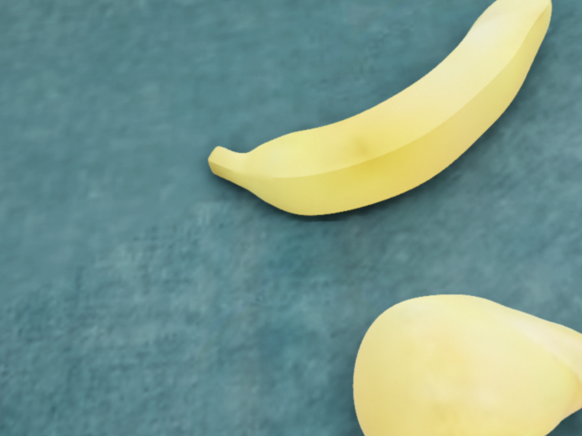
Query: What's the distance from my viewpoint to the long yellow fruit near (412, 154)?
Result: Approx. 0.321 m.
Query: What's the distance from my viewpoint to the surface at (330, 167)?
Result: Approx. 0.317 m.
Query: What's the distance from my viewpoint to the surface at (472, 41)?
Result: Approx. 0.347 m.
